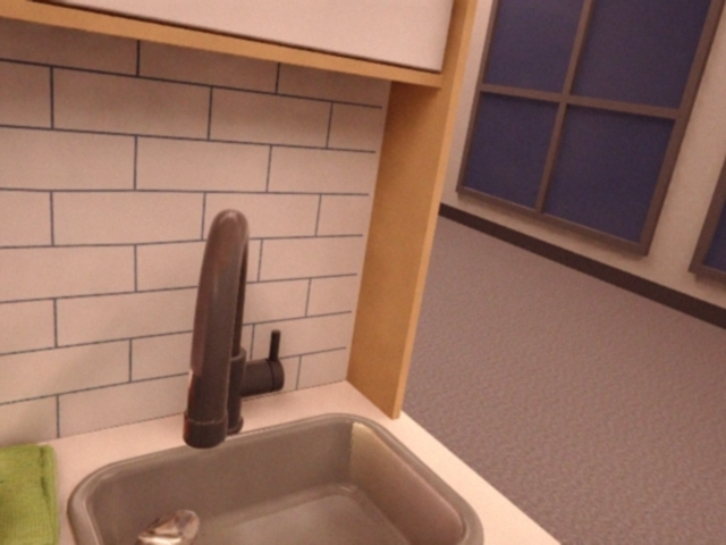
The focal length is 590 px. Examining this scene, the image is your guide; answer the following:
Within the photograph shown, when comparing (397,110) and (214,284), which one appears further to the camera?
(397,110)

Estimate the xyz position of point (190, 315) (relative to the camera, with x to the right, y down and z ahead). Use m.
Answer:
(-0.135, 0.033, 0.463)

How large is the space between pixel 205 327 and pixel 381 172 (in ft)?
0.815

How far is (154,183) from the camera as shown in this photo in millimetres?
414

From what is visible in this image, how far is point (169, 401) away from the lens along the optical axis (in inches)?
18.84

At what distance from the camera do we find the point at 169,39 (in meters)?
0.329

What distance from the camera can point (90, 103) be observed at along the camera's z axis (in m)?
0.375

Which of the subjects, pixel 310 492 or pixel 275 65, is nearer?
pixel 275 65

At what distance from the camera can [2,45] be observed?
1.115 ft

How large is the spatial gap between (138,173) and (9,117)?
8.0cm

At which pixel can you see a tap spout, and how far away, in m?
(214, 329), 0.318 m

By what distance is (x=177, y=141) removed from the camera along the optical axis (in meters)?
0.413

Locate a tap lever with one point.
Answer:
(280, 374)

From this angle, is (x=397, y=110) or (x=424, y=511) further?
(x=397, y=110)

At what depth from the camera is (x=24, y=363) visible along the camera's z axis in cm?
40.6

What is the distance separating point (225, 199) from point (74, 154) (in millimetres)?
106

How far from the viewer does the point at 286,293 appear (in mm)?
507

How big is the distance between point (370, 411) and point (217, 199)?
23.2 cm

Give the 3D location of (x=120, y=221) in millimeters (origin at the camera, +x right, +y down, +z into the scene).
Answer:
(-167, -35, 410)
